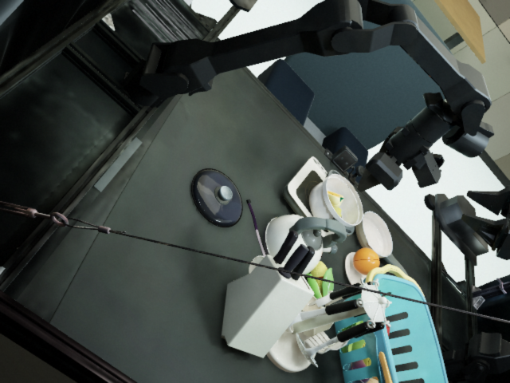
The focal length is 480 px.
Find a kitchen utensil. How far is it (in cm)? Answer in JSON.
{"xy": [346, 305], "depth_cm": 72.4}
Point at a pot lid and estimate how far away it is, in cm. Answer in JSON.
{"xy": [209, 190], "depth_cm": 85.4}
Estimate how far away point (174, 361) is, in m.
0.682
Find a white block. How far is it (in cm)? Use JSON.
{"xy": [252, 295], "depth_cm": 73.4}
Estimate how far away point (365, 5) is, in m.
0.714
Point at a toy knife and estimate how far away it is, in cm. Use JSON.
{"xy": [286, 249], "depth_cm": 73.4}
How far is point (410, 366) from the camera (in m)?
1.068
